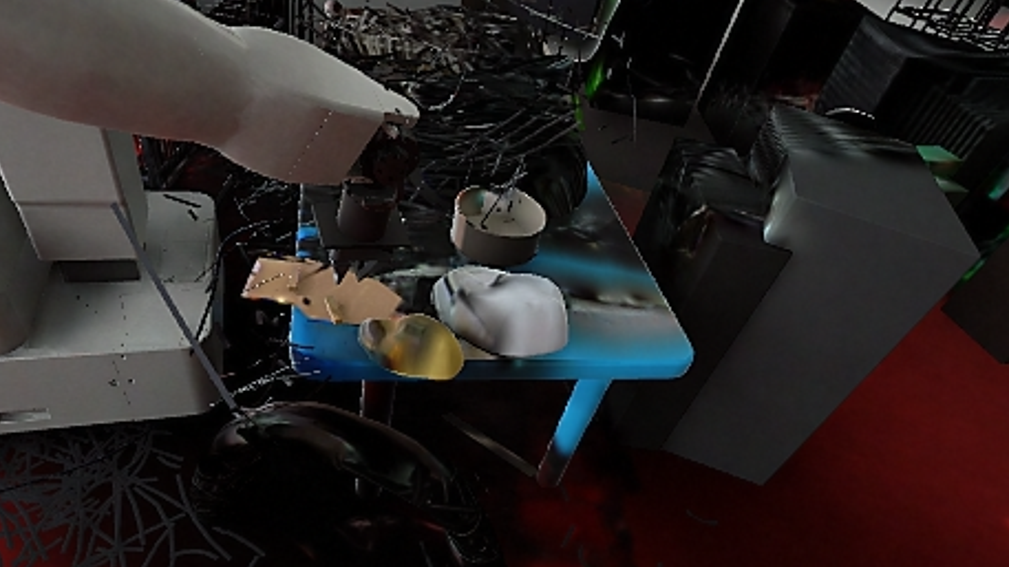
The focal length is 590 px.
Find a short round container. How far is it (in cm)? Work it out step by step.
Location: (500, 248)
Edge pixels: (454, 216), (540, 235)
Apparent span = √((540 - 454)² + (235 - 216)²) = 88 px
True span ≈ 14.2 cm
Depth = focal length × true span / apparent span = 590 × 14.2 / 88 = 95.2 cm
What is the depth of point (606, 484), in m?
1.315
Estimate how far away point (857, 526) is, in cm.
137.4
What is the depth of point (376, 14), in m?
1.356
